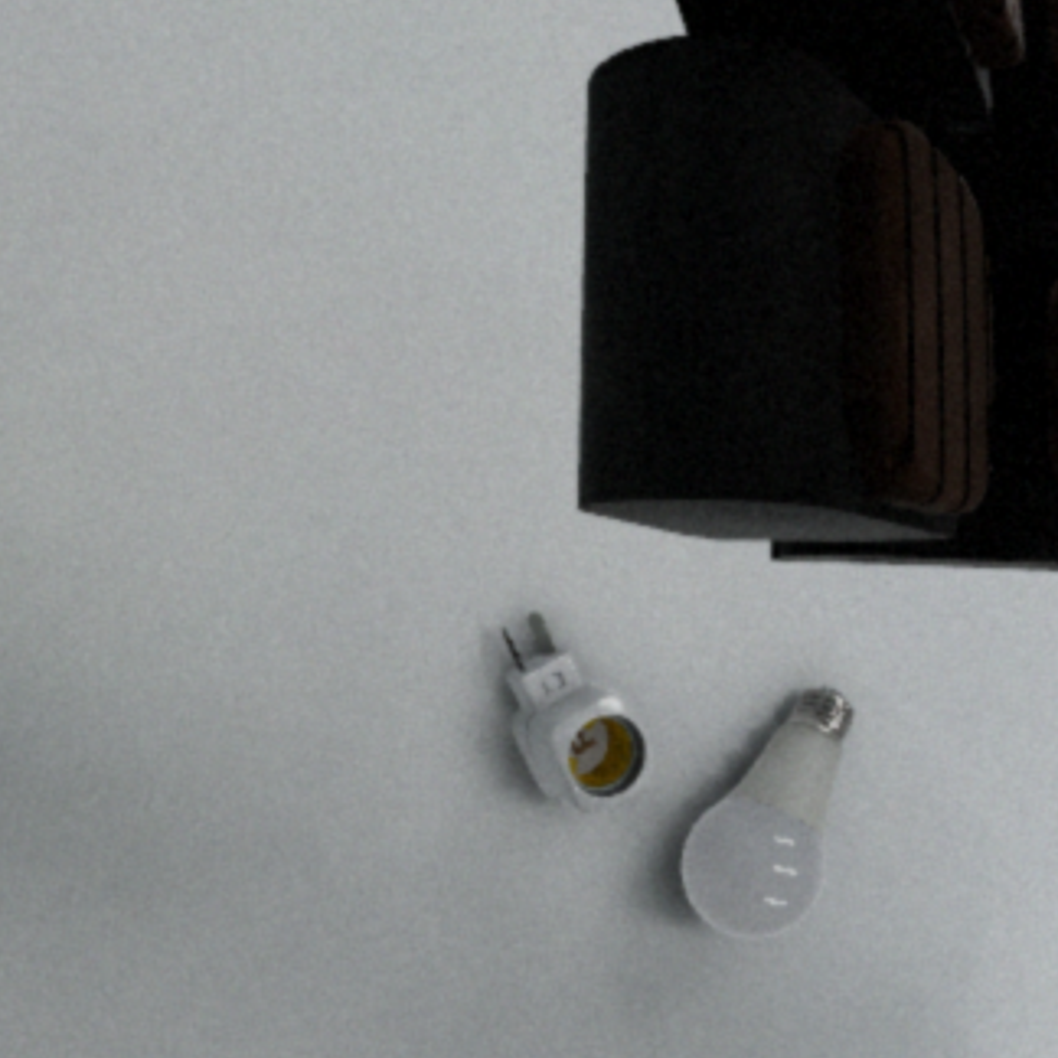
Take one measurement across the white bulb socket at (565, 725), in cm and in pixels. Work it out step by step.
Actual size ≈ 6.7 cm
Endpoints: (509, 669), (633, 793)
Apparent size = √((633 − 509)² + (793 − 669)²) = 175 px
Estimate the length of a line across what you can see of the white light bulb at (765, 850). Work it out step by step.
Actual size ≈ 9.3 cm
Endpoints: (708, 921), (842, 757)
Apparent size = √((842 − 708)² + (921 − 757)²) = 212 px
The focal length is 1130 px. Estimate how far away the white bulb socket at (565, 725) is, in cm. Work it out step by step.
Depth = focal length × actual size ÷ apparent size = 1130 × 6.7 ÷ 175 = 43.3 cm
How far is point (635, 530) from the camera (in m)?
0.460
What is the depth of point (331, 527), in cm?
40.7
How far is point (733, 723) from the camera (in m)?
0.493
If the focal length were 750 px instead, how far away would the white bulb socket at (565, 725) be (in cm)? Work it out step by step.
Depth = focal length × actual size ÷ apparent size = 750 × 6.7 ÷ 175 = 28.7 cm
